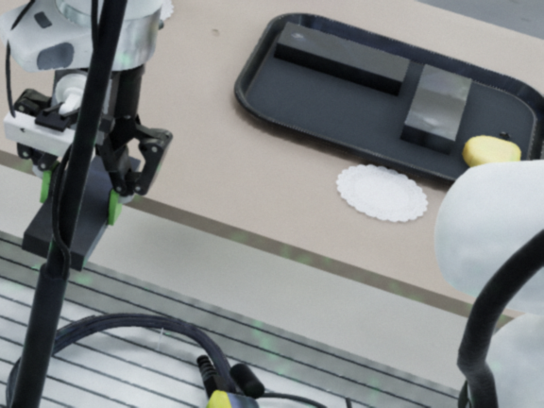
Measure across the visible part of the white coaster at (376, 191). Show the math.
Physical size ≈ 9.5 cm
Edges: (338, 180), (425, 206)
Apparent size = √((425 - 338)² + (206 - 180)²) = 91 px
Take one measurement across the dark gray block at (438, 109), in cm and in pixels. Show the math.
Physical size ≈ 5.7 cm
Edges: (412, 101), (461, 117)
Apparent size = √((461 - 412)² + (117 - 101)²) = 52 px
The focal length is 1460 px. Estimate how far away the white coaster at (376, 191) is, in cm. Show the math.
Distance from the camera = focal length · physical size / apparent size = 1460 · 9.5 / 91 = 152.4 cm
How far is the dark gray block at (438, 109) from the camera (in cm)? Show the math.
Distance from the camera = focal length · physical size / apparent size = 1460 · 5.7 / 52 = 160.0 cm
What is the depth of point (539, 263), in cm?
89.6
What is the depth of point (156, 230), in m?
2.903
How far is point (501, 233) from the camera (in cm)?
105.0
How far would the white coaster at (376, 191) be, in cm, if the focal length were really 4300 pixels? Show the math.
Distance from the camera = focal length · physical size / apparent size = 4300 · 9.5 / 91 = 448.9 cm
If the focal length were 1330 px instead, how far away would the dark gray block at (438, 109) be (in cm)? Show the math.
Distance from the camera = focal length · physical size / apparent size = 1330 · 5.7 / 52 = 145.8 cm
